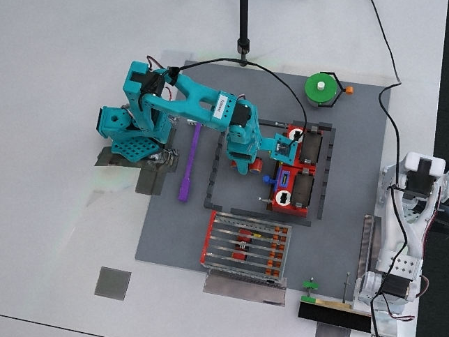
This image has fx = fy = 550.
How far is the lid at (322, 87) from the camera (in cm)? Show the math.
Actual span ≈ 5.7 cm
Opposite edges: (304, 87), (336, 87)
Span in pixels = 336 − 304 = 32 px
Depth = focal length × actual span / span in pixels = 550 × 5.7 / 32 = 98.0 cm
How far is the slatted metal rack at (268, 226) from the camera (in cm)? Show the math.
Actual span ≈ 13.7 cm
Opposite edges: (205, 239), (286, 256)
Span in pixels = √((286 − 205)² + (256 − 239)²) = 83 px
Depth = focal length × actual span / span in pixels = 550 × 13.7 / 83 = 90.8 cm
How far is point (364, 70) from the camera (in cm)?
105.0
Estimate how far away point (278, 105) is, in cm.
104.5
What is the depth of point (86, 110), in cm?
108.6
